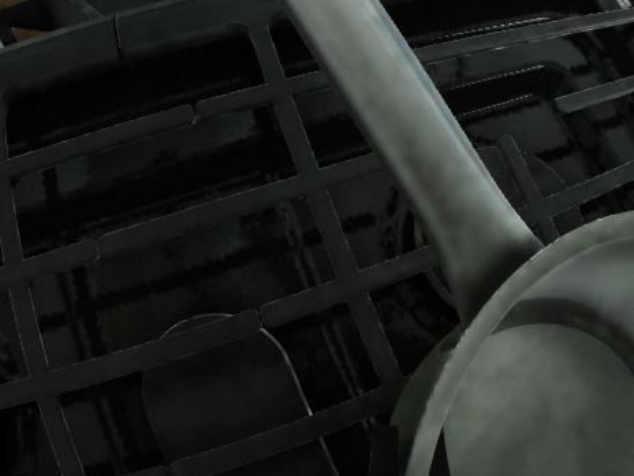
[request] Not the pixel distance, the real one: how far is the surface at (543, 181) from the surface at (157, 92)?
[reply] 23 centimeters
[request] Compared with the surface at (170, 12), is the silver saucepan at (545, 365) farther from the camera?
[reply] no
[request] How much further from the camera does the surface at (107, 267) appear to be than the surface at (396, 409)?
[reply] 11 centimeters
[request] Give the depth of the surface at (157, 92) relative to the camera.
[reply] 28 centimeters
[request] What's the range from the camera to the surface at (543, 181)?
[reply] 29 centimeters
[request] Which object has the greater depth, the surface at (458, 134) or the surface at (578, 424)?
[reply] the surface at (578, 424)
